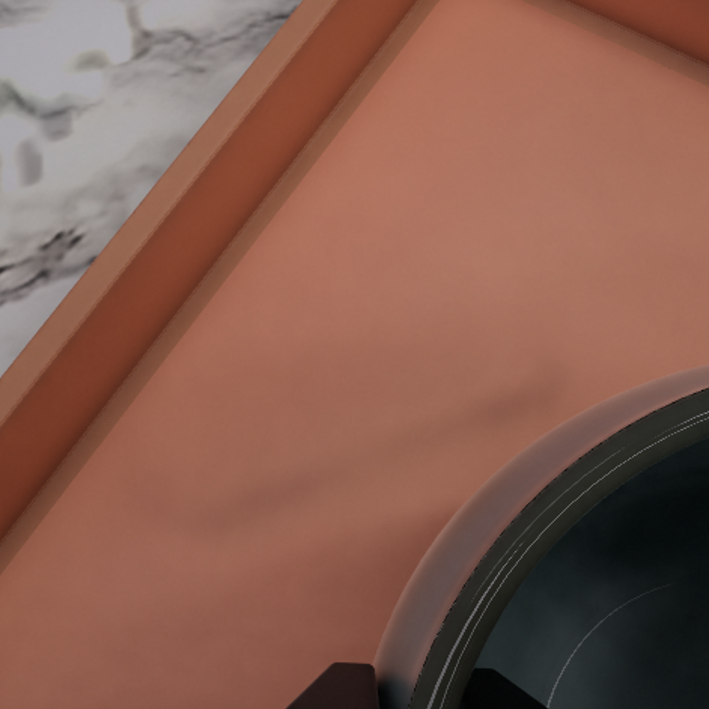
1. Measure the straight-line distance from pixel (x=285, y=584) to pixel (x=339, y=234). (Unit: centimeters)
7.2 cm
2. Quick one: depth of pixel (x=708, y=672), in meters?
0.160 m
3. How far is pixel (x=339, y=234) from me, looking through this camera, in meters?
0.224 m
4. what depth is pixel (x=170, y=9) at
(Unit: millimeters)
279 mm
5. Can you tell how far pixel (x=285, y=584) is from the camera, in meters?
0.201 m
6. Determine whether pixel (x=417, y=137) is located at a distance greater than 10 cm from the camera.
yes
